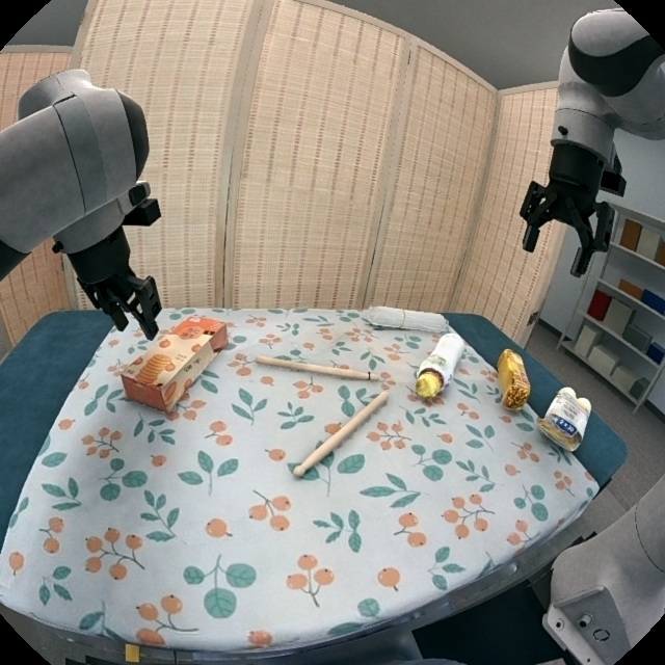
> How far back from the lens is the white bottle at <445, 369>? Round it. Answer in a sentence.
From where the picture was taken, the white bottle at <445, 369> is about 53 centimetres away.
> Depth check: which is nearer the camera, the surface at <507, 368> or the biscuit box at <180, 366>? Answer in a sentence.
Of the surface at <507, 368> and the biscuit box at <180, 366>, the lower depth value goes to the biscuit box at <180, 366>.
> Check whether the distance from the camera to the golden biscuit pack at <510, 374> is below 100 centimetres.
yes
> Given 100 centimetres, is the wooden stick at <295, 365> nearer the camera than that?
yes
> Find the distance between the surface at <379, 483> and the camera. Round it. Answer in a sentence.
Along the camera's viewing axis, the surface at <379, 483> is 36 centimetres out.
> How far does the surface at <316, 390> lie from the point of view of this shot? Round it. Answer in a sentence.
The surface at <316, 390> appears at a camera distance of 53 centimetres.
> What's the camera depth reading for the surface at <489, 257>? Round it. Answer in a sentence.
Seen from the camera, the surface at <489, 257> lies at a depth of 106 centimetres.
